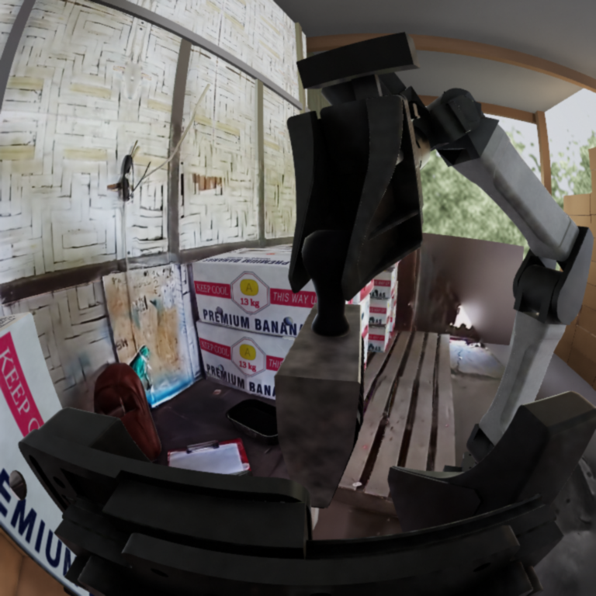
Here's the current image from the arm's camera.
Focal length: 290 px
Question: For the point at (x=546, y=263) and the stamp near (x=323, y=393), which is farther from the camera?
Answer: point at (x=546, y=263)

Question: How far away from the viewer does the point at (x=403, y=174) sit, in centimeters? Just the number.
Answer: 16

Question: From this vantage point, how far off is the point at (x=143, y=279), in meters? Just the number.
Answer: 0.84

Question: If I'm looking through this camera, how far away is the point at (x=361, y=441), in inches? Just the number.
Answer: 54

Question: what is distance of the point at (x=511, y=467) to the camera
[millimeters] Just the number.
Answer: 43

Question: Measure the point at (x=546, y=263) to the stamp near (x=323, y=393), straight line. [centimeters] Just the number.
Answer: 39

